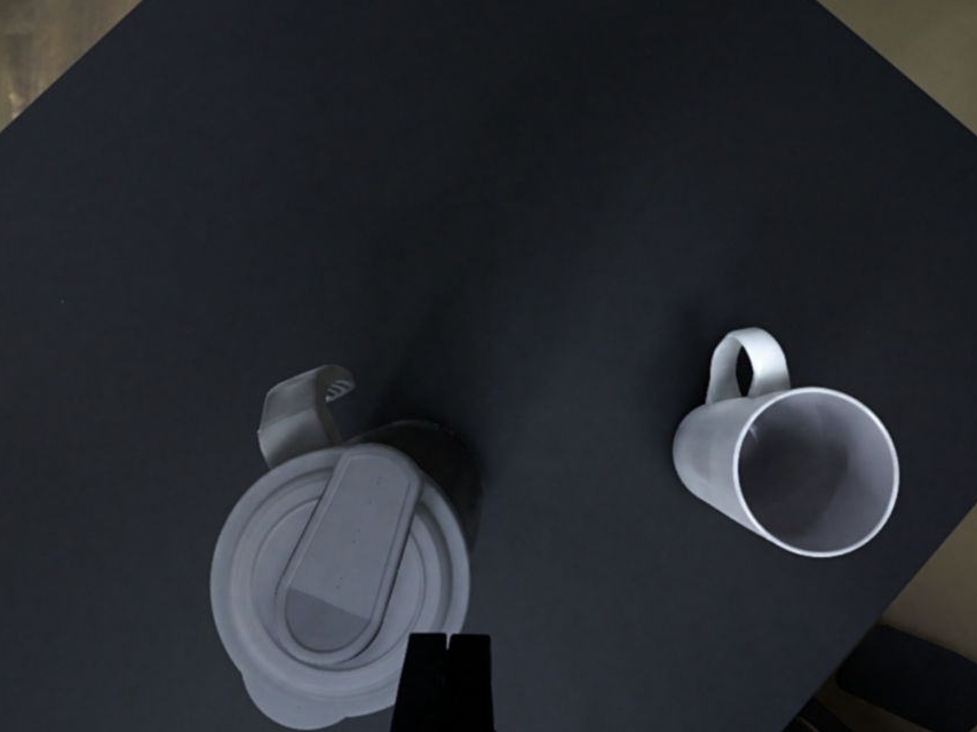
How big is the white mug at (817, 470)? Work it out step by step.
Actual span ≈ 12.4 cm
Edges: (707, 397), (887, 517)
Span in the image = √((887 − 707)² + (517 − 397)²) = 216 px
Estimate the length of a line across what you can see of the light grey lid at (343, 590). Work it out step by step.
Actual span ≈ 8.6 cm
Edges: (299, 456), (383, 709)
Span in the image = √((383 − 299)² + (709 − 456)²) = 267 px
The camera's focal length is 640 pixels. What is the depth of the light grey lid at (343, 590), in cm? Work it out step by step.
Distance = focal length × actual span / span in the image = 640 × 8.6 / 267 = 20.6 cm
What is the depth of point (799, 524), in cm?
36.5
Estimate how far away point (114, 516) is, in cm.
44.2
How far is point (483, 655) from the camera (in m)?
0.114
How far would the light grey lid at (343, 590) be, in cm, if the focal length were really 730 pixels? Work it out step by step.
Distance = focal length × actual span / span in the image = 730 × 8.6 / 267 = 23.5 cm
